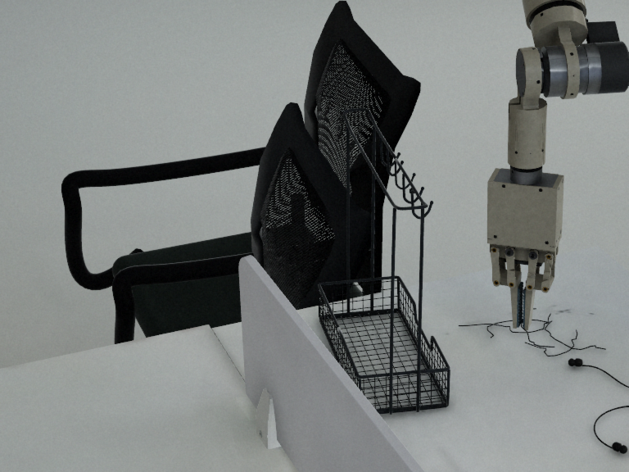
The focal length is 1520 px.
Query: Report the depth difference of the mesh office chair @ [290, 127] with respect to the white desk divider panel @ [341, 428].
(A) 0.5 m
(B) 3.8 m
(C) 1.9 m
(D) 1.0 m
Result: (D) 1.0 m
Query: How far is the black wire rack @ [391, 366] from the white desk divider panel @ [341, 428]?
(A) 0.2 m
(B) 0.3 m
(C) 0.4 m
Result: (B) 0.3 m
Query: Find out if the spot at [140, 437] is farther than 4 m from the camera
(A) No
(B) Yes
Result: (A) No
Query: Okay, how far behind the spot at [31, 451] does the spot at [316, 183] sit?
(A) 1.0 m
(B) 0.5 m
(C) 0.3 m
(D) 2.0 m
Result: (B) 0.5 m
